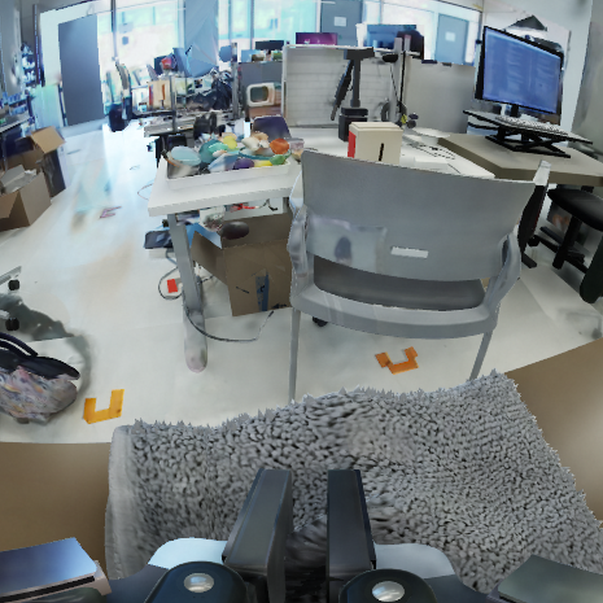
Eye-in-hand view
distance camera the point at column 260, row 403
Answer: In camera coordinates, the point at column 260, row 403 has a depth of 1142 mm.
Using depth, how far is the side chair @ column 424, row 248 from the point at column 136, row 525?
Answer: The vector from the side chair @ column 424, row 248 to the point at column 136, row 525 has a length of 680 mm.
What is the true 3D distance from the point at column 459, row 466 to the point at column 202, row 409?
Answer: The estimated distance from the point at column 202, row 409 to the point at column 459, row 466 is 1122 mm.
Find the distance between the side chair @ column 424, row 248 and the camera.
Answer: Along the camera's viewing axis, the side chair @ column 424, row 248 is 680 mm out.
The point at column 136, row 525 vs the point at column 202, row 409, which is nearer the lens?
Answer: Of the point at column 136, row 525 and the point at column 202, row 409, the shallower in depth is the point at column 136, row 525.
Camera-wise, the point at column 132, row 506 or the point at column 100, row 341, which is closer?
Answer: Looking at the point at column 132, row 506 and the point at column 100, row 341, the camera sits closer to the point at column 132, row 506.
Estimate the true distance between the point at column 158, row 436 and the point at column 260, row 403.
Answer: The 3D distance between the point at column 158, row 436 and the point at column 260, row 403 comes to 1076 mm.
